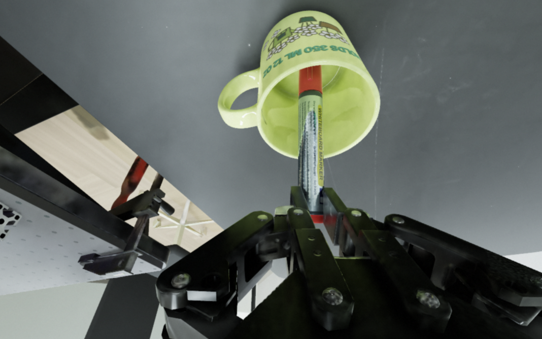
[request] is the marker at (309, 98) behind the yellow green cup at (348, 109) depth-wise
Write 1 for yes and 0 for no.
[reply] 0
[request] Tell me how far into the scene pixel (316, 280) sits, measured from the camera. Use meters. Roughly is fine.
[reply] 0.07 m
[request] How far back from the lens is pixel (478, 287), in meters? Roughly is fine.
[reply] 0.09 m
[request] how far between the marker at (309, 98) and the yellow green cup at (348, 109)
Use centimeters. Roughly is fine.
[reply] 6 cm
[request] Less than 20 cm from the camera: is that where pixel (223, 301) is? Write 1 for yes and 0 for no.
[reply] 1
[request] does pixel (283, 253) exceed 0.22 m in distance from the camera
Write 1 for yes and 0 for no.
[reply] 0
